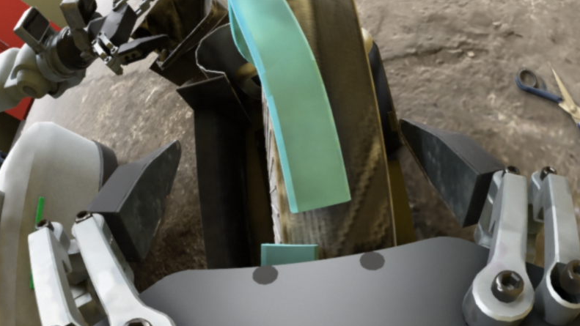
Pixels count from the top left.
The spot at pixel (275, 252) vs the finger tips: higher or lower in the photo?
Lower.
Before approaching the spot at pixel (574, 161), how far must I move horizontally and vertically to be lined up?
Right: 324 millimetres, down: 70 millimetres.
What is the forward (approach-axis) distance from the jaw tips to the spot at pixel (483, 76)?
180 millimetres.
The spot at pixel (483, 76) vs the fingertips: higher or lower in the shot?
Higher.
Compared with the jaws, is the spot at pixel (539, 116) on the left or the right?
Right.
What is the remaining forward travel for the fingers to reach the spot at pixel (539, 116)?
105 millimetres.
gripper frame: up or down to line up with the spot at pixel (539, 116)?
Down.
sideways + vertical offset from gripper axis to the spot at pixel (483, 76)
Right: 261 millimetres, down: 14 millimetres.
